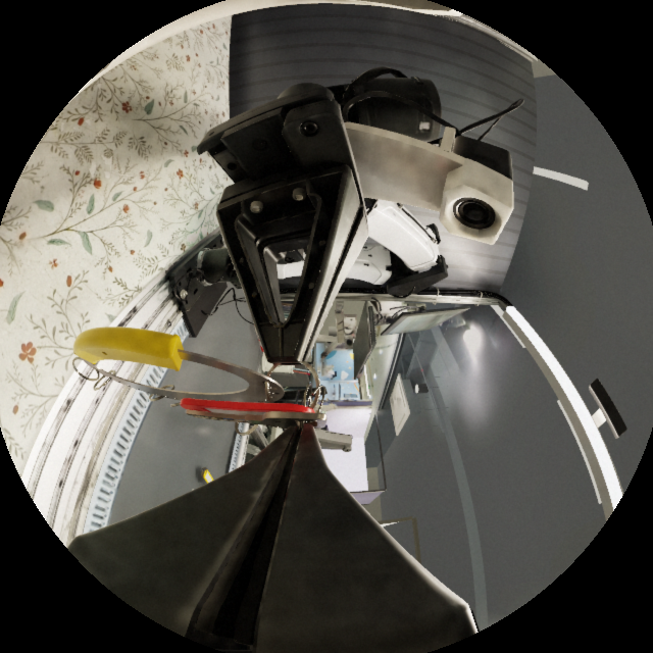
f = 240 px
depth reading for the red key tag at [297, 417]: 64 mm
extra depth of the surface at [428, 297] over the surface at [107, 287]: 571 mm
Distance (the surface at [107, 287], the red key tag at [297, 417]): 272 mm
the surface at [283, 145] depth from viewpoint: 74 mm
closest between the surface at [194, 208] and the surface at [318, 234]: the surface at [318, 234]
depth at the surface at [434, 184]: 90 mm
the surface at [215, 85] camera distance: 277 mm
